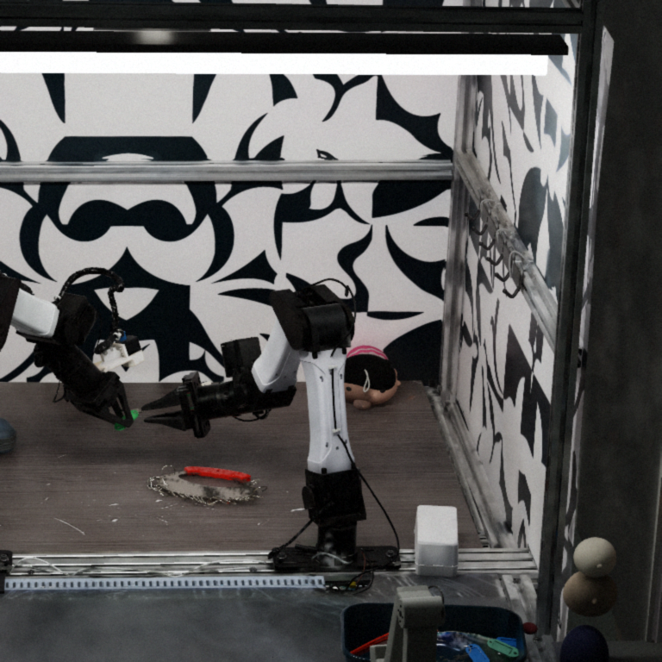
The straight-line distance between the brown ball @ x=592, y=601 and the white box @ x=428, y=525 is 42 cm.
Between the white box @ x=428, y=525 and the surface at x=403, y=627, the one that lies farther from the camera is the white box @ x=428, y=525.
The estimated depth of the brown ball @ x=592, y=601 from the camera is 390 cm.
